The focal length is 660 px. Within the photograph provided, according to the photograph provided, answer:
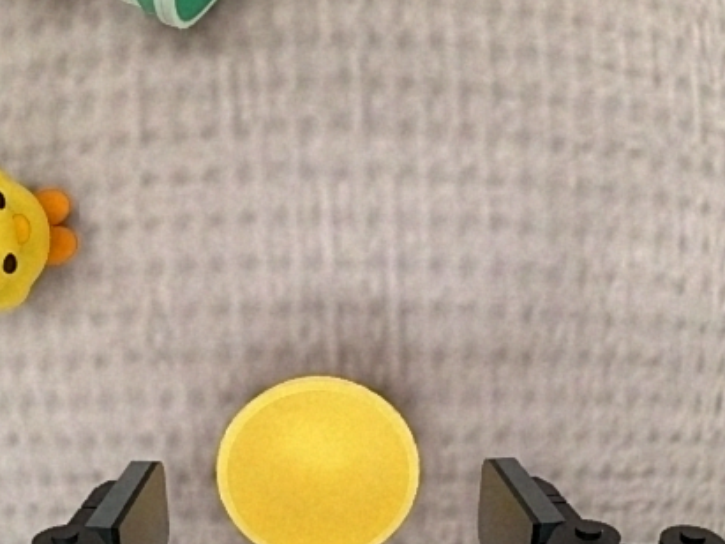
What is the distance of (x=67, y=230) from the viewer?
0.156 m

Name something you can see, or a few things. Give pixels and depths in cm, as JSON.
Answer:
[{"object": "yellow chick toy", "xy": [2, 258], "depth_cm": 12.8}, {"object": "yellow bowl", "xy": [307, 484], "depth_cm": 17.0}]

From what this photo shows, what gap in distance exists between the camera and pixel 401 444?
15.7 cm

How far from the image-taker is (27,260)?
141 millimetres

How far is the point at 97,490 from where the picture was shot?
0.421 ft

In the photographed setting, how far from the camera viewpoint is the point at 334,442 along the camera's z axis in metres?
0.170

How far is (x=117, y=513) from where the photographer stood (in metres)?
0.110

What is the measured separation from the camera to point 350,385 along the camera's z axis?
0.150m
